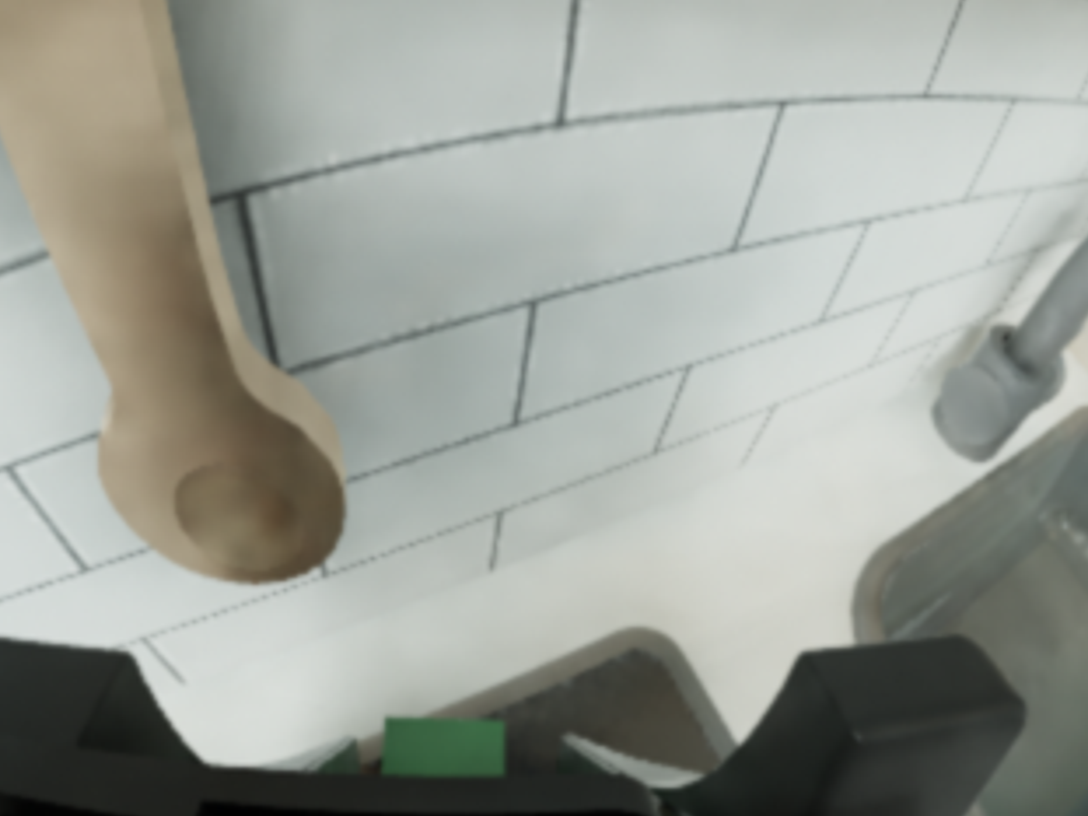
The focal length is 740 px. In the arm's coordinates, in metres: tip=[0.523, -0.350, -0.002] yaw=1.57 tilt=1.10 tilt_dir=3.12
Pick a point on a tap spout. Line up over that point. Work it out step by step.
Tap spout: at (1082, 292)
Where the gripper would land: (455, 777)
Error right in the image ≈ 0.215 m
Error up in the image ≈ 0.115 m
Image right, in the arm's axes = (cos(yaw), sin(yaw)) = (cos(1.57), sin(1.57)) = (0.001, 1.000)
Image up, in the arm's axes = (-sin(yaw), cos(yaw)) = (-1.000, 0.001)
Move = error right × image right + error up × image up = 0.215 × (0.001, 1.000) + 0.115 × (-1.000, 0.001) = (-0.115, 0.215) m
New position = tip + move = (0.523, -0.350) + (-0.115, 0.215) = (0.408, -0.135) m
Distance to move = √((-0.115)² + 0.215²) = 0.244 m
Lined up before moving (within 0.02 m)? 0.244 ≥ 0.02, so no
